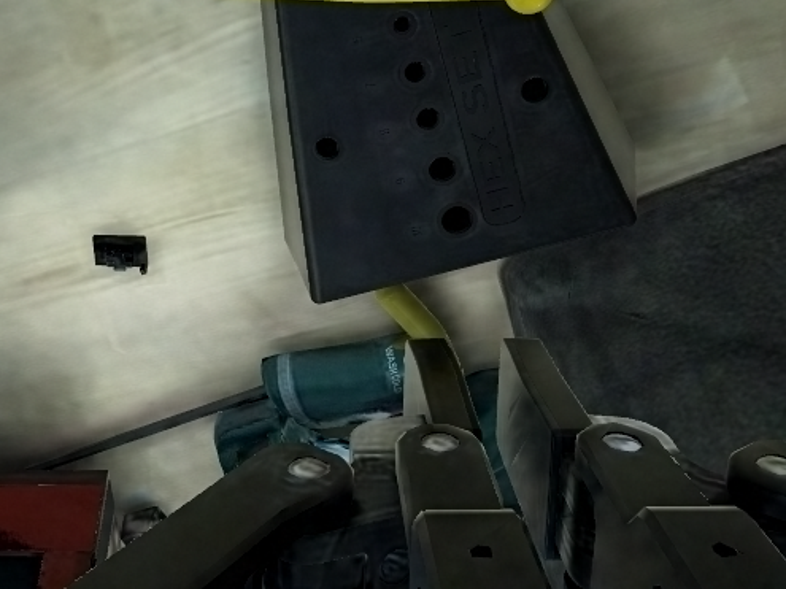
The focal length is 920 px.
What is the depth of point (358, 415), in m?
0.466
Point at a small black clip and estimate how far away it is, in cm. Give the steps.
Location: (135, 251)
Opposite edges: (93, 254), (147, 254)
Apparent size = 147 - 93 = 54 px
True size ≈ 2.4 cm
Distance = focal length · true size / apparent size = 920 · 2.4 / 54 = 40.9 cm
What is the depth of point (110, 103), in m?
0.370
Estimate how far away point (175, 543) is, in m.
0.102
